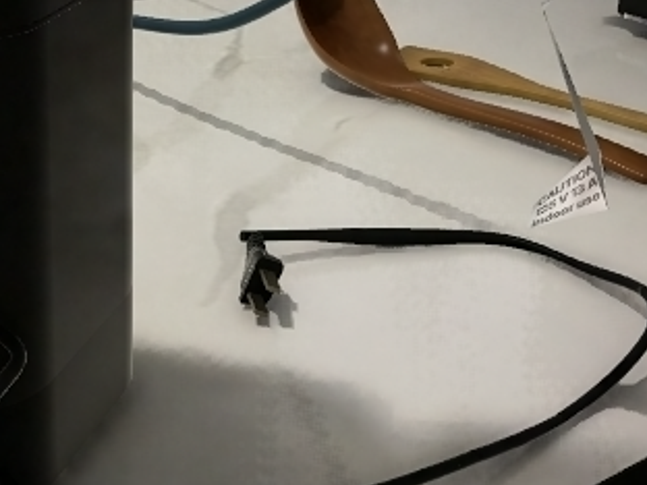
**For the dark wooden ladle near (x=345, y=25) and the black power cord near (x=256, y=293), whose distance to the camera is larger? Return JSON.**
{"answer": "dark wooden ladle"}

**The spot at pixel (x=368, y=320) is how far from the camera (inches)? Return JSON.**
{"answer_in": 24.8}

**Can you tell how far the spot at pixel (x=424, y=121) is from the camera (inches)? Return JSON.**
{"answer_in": 34.5}

